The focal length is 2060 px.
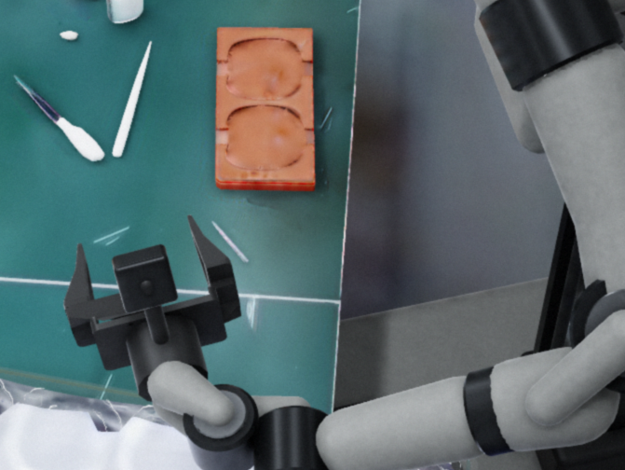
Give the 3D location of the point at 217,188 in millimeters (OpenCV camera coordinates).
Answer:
(-91, -44, 1977)

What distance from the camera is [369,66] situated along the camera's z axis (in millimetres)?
3069

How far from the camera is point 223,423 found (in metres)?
1.558

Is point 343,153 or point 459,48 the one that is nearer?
point 343,153

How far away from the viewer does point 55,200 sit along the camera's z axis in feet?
6.448

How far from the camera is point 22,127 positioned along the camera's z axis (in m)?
2.014

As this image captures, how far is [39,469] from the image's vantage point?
1.711 m

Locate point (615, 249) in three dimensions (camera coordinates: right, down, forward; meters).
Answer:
(0.211, 0.010, 1.441)

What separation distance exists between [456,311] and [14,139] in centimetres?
77.2

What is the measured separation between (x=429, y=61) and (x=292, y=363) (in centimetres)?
128.0

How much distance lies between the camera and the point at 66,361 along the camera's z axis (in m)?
1.865

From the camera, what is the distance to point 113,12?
2076 millimetres

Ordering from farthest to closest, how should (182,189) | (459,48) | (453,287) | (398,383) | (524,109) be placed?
(459,48) > (453,287) > (398,383) > (182,189) > (524,109)

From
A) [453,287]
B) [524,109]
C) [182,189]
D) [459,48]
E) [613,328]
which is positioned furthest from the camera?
[459,48]

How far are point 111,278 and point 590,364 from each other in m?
0.617

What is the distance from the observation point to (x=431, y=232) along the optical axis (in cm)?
290.2

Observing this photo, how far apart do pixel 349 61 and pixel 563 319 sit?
1.304ft

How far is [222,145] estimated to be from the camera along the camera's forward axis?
1990 millimetres

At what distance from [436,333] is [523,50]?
1157 millimetres

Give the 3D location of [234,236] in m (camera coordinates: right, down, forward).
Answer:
(-0.074, 0.001, 1.947)

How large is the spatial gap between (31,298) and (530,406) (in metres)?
0.608

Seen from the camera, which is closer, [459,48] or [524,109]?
[524,109]

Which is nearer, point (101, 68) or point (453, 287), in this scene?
point (101, 68)
